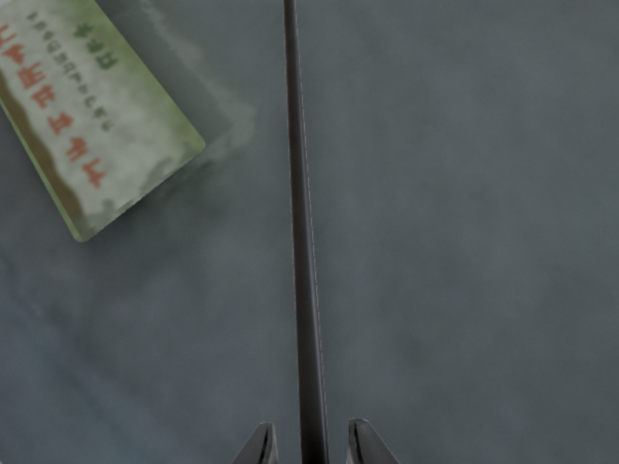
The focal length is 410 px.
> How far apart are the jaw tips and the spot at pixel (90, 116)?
13.0 centimeters
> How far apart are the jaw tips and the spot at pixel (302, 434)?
0.8 centimeters
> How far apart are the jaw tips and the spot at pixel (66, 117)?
13.6 centimeters
